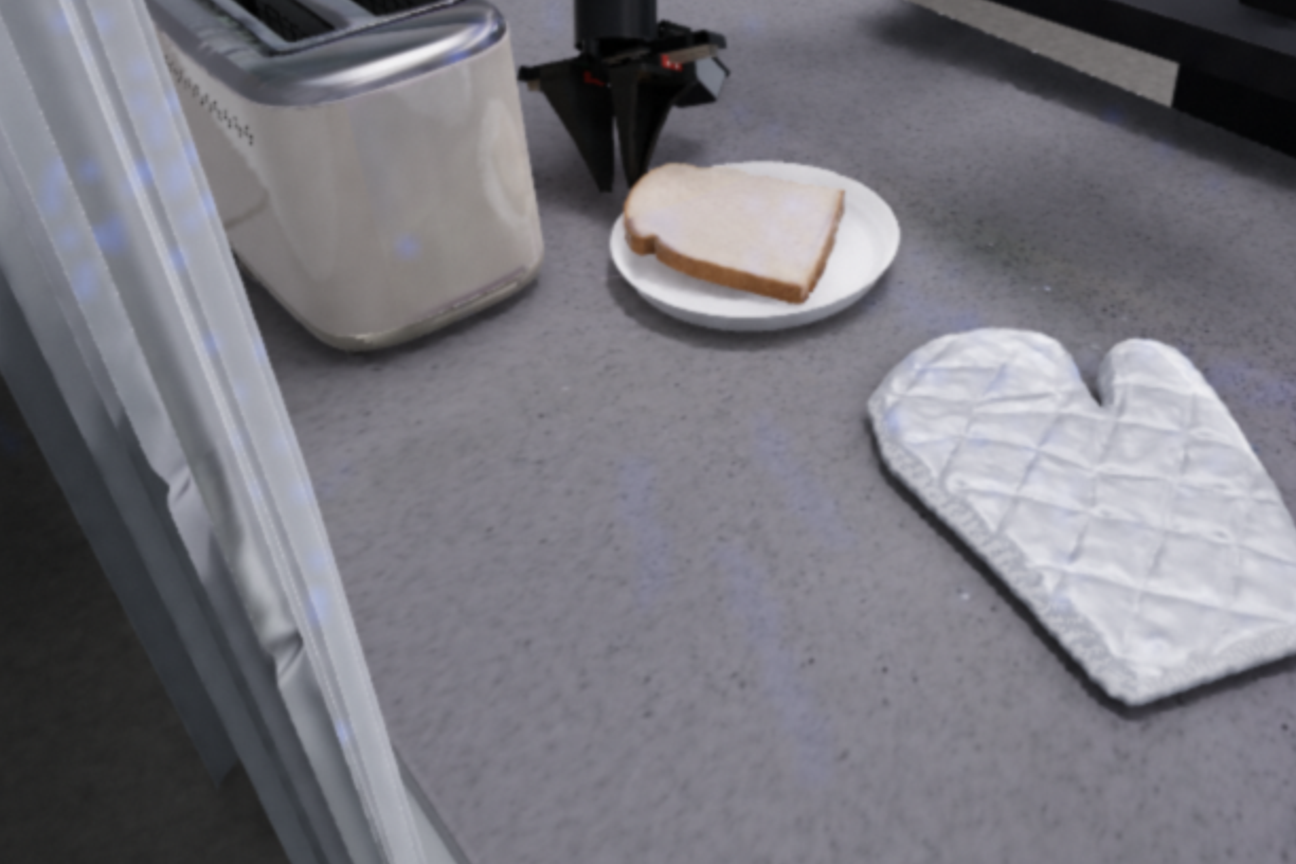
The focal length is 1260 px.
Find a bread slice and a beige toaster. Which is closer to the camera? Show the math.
Bread slice: pixel (706, 229), depth ≈ 81.6 cm
Beige toaster: pixel (403, 106), depth ≈ 68.4 cm
Comparison: 68.4 < 81.6
Closer to the camera: beige toaster
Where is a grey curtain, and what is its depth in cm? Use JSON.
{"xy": [204, 555], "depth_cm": 70.5}
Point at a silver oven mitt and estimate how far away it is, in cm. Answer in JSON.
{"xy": [1119, 551], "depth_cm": 59.5}
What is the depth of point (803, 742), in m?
0.54
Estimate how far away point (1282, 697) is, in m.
0.55
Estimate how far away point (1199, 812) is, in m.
0.51
